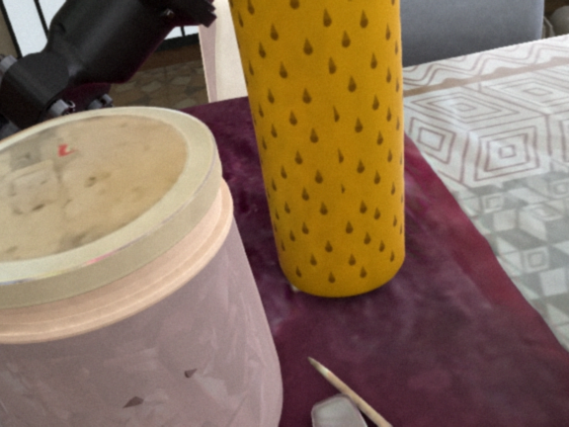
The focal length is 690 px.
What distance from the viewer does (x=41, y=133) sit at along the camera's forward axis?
9.62 inches

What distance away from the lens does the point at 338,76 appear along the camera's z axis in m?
0.262

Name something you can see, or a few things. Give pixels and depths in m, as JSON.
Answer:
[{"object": "yellow bottle", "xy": [343, 188], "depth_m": 0.290}, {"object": "wooden skewer", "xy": [357, 401], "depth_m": 0.268}]

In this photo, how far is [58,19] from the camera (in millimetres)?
340

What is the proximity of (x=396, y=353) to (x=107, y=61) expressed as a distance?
0.197 metres

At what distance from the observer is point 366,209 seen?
0.298 metres

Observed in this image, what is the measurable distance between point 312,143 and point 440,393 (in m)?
0.110

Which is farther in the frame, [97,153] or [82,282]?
[97,153]

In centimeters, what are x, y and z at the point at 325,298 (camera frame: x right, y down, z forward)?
(1.9, 4.0, 32.6)

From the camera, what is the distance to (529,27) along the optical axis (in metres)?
0.644

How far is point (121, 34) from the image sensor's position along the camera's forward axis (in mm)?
336

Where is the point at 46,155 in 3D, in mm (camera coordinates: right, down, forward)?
(-80, -19, 230)

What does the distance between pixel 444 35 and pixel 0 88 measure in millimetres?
458

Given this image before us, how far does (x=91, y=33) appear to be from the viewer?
1.094ft

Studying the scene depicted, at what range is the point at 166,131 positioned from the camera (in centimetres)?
22.8

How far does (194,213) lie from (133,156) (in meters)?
0.039

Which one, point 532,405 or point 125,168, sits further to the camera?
point 532,405

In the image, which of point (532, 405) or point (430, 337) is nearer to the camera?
point (532, 405)
